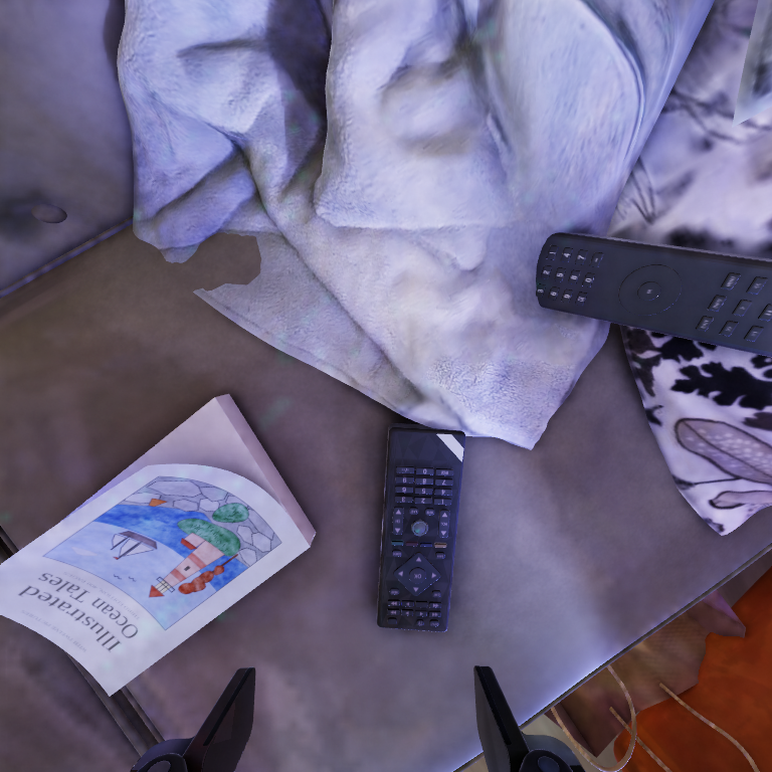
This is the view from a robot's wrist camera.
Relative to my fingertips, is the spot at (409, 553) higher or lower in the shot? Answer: higher
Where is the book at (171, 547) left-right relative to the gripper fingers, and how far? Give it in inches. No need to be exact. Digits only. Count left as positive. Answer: 6
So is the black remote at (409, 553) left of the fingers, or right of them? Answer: right
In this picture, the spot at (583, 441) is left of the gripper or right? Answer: right
